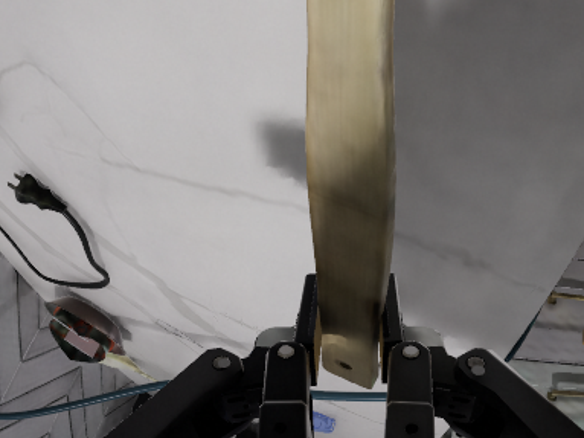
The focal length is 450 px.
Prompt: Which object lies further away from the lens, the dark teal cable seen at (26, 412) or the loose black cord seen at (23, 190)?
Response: The dark teal cable is the farther one.

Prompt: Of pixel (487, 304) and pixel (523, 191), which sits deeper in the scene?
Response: Probably pixel (487, 304).

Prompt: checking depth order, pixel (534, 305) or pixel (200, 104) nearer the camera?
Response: Pixel (200, 104) is the nearer one.

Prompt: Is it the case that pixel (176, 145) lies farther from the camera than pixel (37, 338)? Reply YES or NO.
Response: NO

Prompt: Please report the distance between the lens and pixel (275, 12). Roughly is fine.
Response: It's roughly 0.15 m from the lens.

